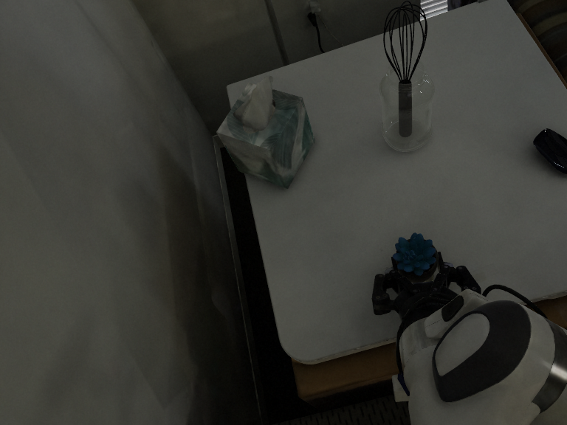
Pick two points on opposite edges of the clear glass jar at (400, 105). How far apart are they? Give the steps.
True size: about 8.0 cm
Endpoints: (381, 107), (431, 104)
Size in the image = sqrt((431 - 381)^2 + (107 - 104)^2) = 50 px
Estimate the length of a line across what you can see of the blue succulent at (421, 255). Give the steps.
True size: about 5.8 cm
Endpoints: (397, 265), (436, 249)
Size in the image = sqrt((436 - 397)^2 + (265 - 249)^2) = 42 px
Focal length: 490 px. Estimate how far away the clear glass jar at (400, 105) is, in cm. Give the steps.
Distance = focal length * true size / size in the image = 490 * 8.0 / 50 = 78.4 cm
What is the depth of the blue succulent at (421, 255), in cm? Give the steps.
Distance = focal length * true size / size in the image = 490 * 5.8 / 42 = 67.7 cm
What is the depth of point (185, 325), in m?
0.980
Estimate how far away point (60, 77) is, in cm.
76.2
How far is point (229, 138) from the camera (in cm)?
83.7
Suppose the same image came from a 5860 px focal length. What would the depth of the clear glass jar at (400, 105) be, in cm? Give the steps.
Distance = focal length * true size / size in the image = 5860 * 8.0 / 50 = 937.6 cm
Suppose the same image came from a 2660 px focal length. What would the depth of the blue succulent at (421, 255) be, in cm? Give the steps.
Distance = focal length * true size / size in the image = 2660 * 5.8 / 42 = 367.3 cm
